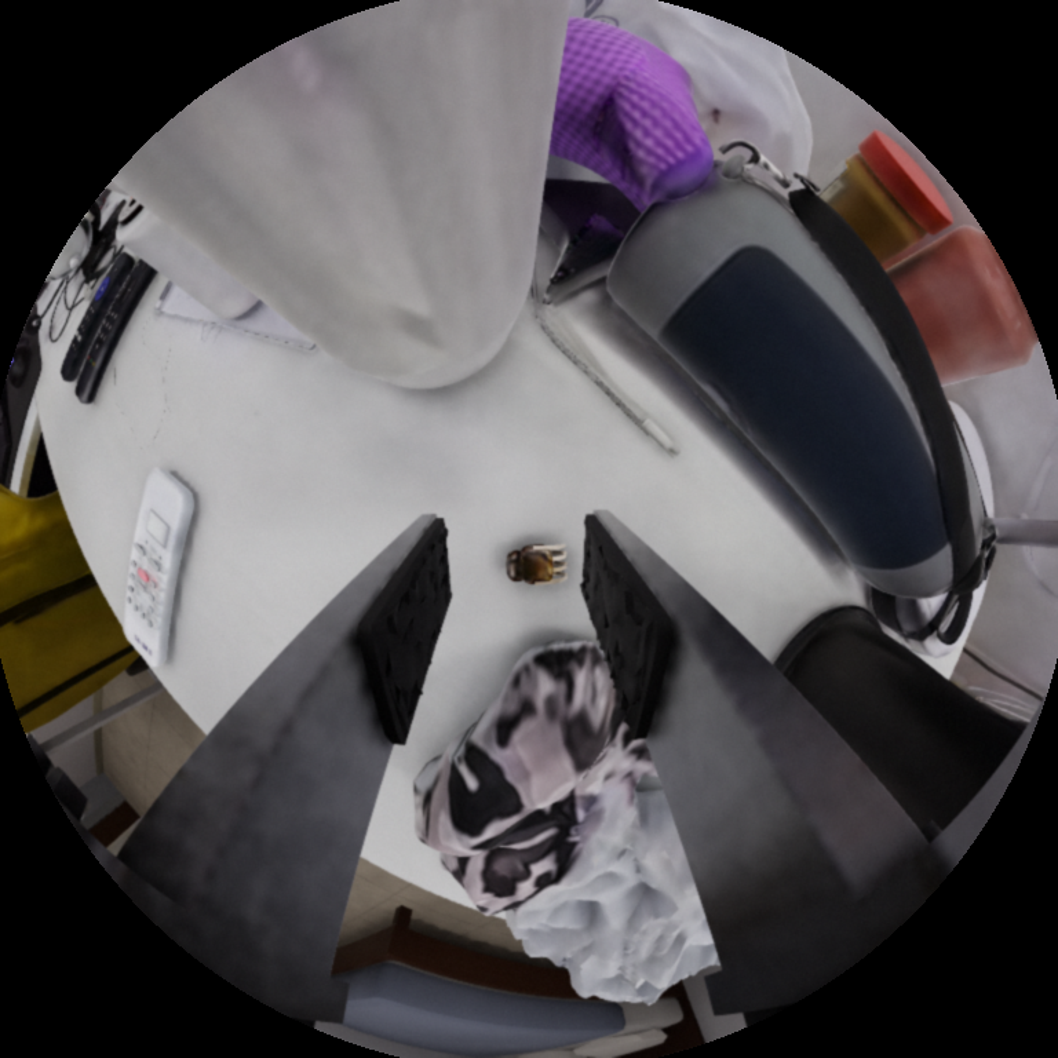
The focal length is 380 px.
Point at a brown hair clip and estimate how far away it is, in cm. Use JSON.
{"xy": [539, 562], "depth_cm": 16.3}
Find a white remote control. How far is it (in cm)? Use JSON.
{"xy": [166, 515], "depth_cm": 15.2}
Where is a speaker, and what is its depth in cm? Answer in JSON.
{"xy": [739, 323], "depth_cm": 10.1}
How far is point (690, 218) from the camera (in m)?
0.085
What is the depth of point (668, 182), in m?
0.076
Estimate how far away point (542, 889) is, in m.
0.126
